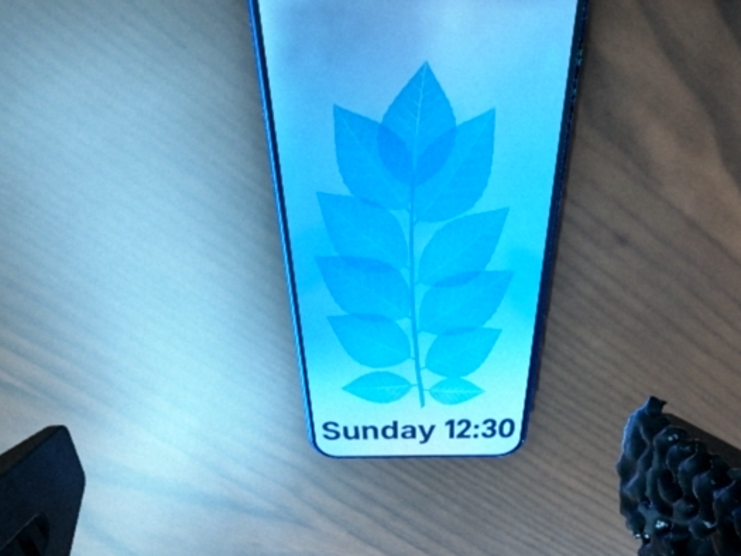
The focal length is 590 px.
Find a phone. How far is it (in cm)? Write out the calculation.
Pixel: (410, 308)
Opposite edges: (279, 229), (556, 229)
Size in the image = 556 − 279 = 277 px
True size ≈ 7.6 cm
Distance from the camera = focal length × true size / size in the image = 590 × 7.6 / 277 = 16.2 cm
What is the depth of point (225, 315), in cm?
18.9
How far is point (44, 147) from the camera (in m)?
0.160
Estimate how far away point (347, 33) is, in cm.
13.5
